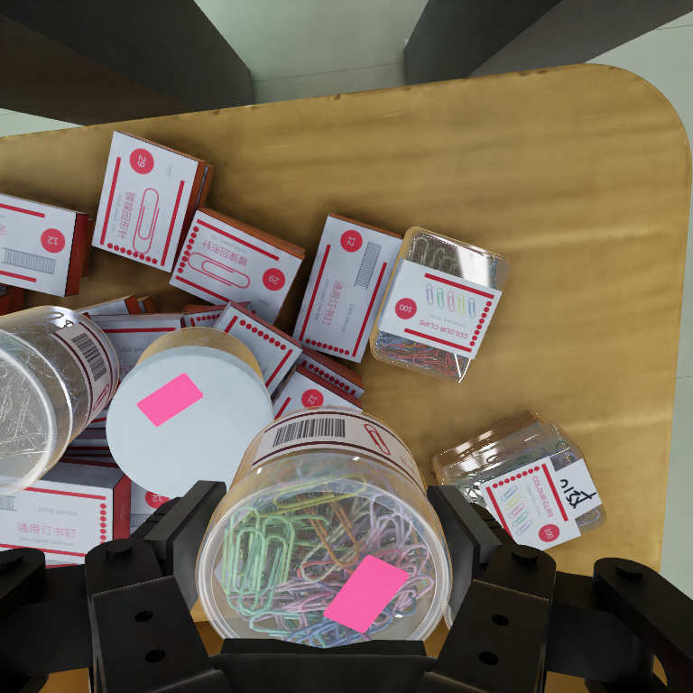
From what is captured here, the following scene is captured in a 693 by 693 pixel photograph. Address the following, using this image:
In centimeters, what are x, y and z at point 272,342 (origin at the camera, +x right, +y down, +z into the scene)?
(-3.3, -0.2, 23.5)

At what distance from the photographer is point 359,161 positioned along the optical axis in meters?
0.257

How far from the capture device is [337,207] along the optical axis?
0.264m

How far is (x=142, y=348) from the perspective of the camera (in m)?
0.240

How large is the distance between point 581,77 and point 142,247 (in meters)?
0.221

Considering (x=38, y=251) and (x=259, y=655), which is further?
(x=38, y=251)

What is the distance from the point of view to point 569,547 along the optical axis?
1.078ft

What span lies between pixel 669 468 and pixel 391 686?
1.633 meters

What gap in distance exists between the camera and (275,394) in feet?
0.868

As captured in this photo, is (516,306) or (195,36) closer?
(516,306)

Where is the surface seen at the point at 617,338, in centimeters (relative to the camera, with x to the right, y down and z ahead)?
(14.9, -0.4, 28.7)

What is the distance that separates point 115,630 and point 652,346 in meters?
0.299

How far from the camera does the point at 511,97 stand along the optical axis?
0.250 meters

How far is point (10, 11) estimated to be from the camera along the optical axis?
0.874ft

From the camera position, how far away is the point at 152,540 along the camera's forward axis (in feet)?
0.357

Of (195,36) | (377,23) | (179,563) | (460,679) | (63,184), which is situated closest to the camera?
(460,679)

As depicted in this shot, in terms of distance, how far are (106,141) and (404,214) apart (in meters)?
0.150

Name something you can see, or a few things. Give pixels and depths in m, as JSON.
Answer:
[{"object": "staple carton", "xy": [348, 301], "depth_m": 0.264}, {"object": "clear paper clip tub", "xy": [367, 443], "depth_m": 0.132}, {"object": "paper clip carton", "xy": [219, 254], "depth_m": 0.241}]
